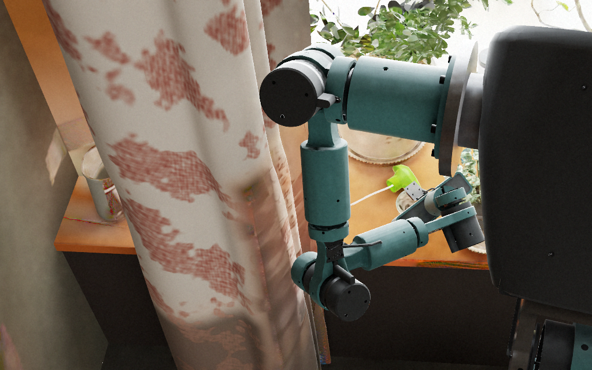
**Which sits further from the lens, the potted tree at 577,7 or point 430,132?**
potted tree at 577,7

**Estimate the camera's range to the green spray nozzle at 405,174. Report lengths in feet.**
5.8

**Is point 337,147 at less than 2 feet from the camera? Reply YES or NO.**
NO

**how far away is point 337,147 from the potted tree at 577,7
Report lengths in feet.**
2.4

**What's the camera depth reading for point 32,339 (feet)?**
5.5

